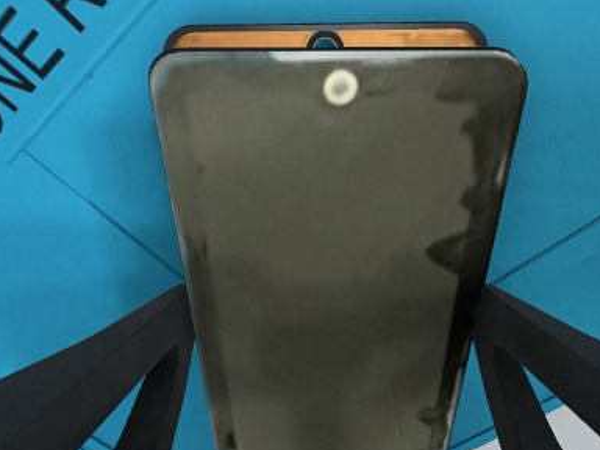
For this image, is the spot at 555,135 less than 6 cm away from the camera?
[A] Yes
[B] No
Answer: B
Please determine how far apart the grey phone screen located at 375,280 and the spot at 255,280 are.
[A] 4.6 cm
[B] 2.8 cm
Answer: B
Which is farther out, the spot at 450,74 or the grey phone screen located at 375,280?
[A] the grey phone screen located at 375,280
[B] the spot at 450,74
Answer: A
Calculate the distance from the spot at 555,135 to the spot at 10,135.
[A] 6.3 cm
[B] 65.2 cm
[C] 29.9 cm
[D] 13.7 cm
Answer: D
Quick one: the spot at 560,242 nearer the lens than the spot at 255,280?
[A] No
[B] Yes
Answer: A
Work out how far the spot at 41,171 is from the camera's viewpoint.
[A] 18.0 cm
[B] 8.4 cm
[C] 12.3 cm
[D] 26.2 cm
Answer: C
